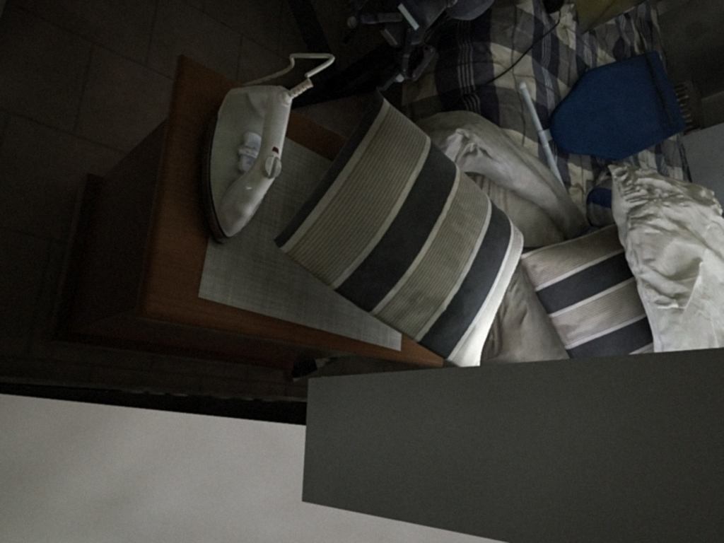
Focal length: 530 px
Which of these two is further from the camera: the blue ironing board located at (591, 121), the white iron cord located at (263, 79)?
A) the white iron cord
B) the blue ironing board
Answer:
B
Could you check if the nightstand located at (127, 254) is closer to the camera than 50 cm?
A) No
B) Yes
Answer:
A
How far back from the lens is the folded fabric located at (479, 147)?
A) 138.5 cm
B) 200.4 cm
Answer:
A
